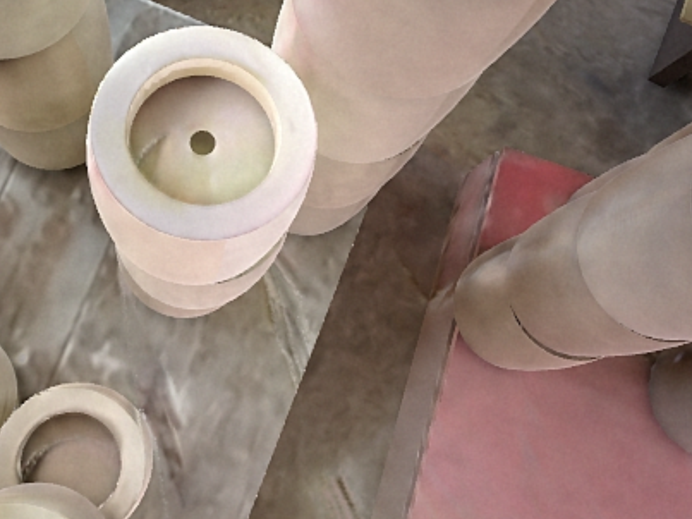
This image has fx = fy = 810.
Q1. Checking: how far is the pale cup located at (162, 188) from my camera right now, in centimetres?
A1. ~44.3 centimeters.

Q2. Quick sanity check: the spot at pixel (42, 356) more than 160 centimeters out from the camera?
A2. No.

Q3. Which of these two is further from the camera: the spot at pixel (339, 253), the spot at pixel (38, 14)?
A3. The spot at pixel (339, 253).

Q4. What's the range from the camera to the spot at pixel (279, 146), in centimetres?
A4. ~44.7 centimeters.

